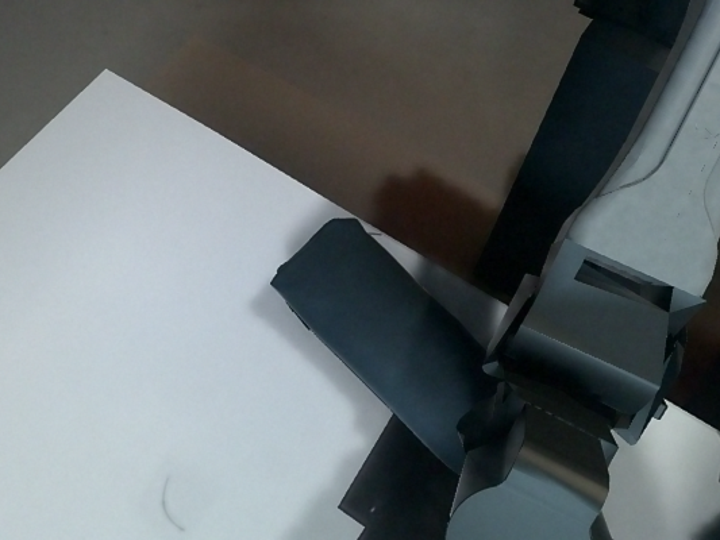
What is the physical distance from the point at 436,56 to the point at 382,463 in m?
1.311

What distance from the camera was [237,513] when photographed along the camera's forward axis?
41.8 centimetres

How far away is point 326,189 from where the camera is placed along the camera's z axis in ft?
4.548

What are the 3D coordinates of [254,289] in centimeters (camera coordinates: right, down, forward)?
(-8.5, 1.6, 48.3)

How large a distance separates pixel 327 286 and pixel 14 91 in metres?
1.451

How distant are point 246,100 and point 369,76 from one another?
0.313m

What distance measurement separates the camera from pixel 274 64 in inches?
60.14

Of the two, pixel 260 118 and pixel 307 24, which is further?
pixel 307 24

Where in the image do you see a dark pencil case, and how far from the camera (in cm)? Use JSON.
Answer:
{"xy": [403, 342], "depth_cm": 40.2}

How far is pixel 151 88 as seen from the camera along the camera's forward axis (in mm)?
1499

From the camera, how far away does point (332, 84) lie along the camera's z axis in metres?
1.502

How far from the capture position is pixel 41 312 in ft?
1.558

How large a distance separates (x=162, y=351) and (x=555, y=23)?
1472mm

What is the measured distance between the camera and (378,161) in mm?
1416

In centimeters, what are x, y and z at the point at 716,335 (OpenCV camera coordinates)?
(72.9, 13.4, 125.4)

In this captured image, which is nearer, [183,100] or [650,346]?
[650,346]

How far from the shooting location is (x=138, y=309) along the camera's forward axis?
1.561 ft

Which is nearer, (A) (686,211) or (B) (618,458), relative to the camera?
(A) (686,211)
